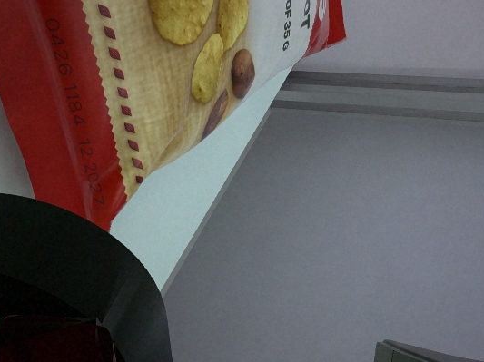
The lateral offset of the surface at 69,128 from the gripper fingertips is 60 millimeters left.
To be level with the surface at 43,135, the gripper must still advance 95 millimeters.
The surface at 155,166 is located 139 millimeters from the end effector's fingertips.
With the gripper as reference, the surface at 43,135 sits to the left.
Projected onto the approach axis, the distance from the fingertips to the surface at 69,128 comes to 104 millimeters.
